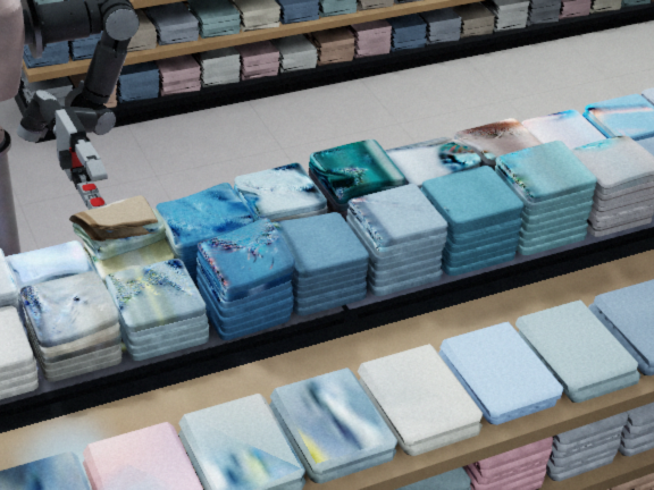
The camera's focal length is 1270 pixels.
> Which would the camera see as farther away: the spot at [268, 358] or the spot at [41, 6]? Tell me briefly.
Farther: the spot at [41, 6]
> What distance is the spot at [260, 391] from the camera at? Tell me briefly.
260 centimetres.
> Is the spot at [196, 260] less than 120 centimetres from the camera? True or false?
false
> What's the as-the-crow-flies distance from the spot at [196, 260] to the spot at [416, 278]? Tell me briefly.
Best guess: 50 centimetres.
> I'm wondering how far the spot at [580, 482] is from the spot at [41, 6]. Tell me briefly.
~180 centimetres
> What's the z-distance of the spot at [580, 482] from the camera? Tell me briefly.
277 centimetres or so.
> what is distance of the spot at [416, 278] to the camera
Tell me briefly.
Roughly 287 centimetres.
